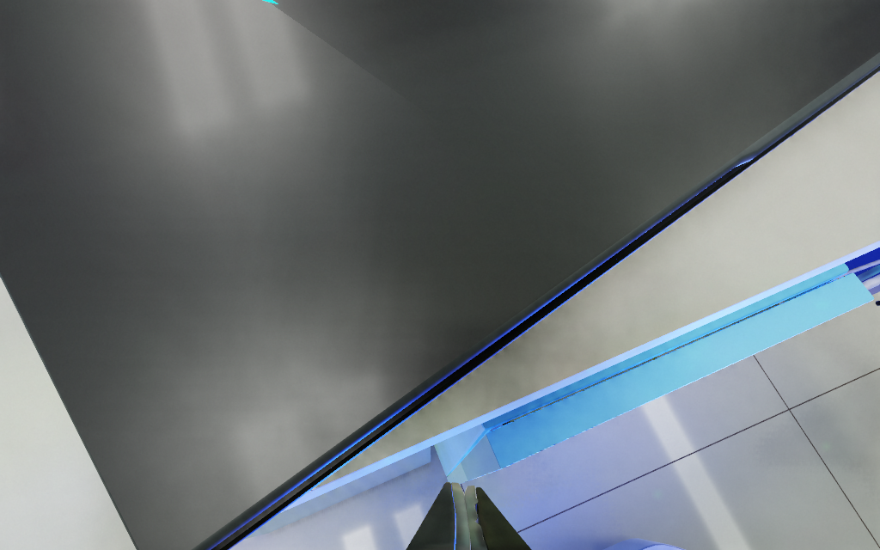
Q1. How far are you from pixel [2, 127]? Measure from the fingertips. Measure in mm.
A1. That's about 116 millimetres.

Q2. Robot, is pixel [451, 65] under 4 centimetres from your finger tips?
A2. No.

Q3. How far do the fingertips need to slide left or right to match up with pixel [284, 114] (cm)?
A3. Approximately 4 centimetres to the left.

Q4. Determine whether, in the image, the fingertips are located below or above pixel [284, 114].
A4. In the image, the fingertips are below pixel [284, 114].

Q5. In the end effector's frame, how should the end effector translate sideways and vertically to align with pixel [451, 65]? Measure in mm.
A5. Move the gripper 2 millimetres to the left and 80 millimetres up.

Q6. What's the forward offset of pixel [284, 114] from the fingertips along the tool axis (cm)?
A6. Around 3 centimetres to go.

